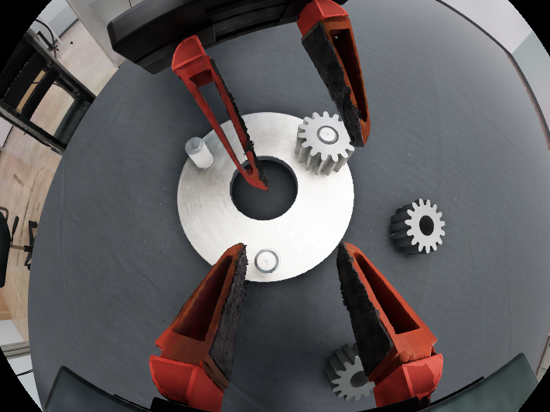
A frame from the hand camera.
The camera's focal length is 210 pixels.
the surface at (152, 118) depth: 7.3 inches
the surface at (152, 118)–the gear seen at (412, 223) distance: 10.0 inches
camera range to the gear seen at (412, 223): 5.2 inches
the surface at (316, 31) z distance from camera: 2.8 inches
